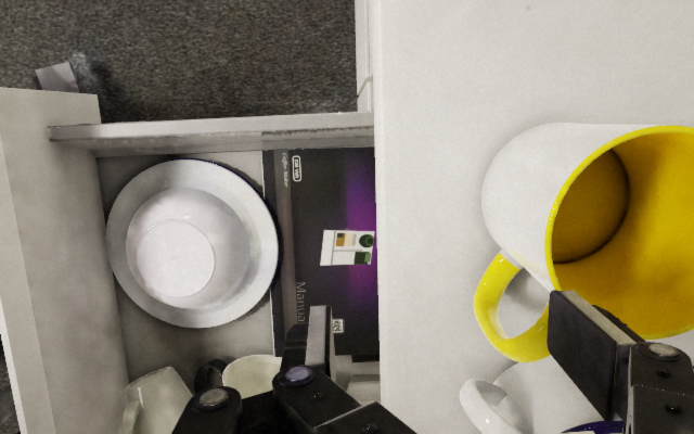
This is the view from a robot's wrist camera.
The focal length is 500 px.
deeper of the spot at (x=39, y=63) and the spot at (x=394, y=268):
the spot at (x=39, y=63)
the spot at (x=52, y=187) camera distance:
40.1 centimetres
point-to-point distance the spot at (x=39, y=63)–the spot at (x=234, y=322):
96.7 centimetres
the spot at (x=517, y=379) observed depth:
28.0 centimetres
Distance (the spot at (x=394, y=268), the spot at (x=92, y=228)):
31.5 centimetres
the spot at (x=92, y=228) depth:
46.0 centimetres
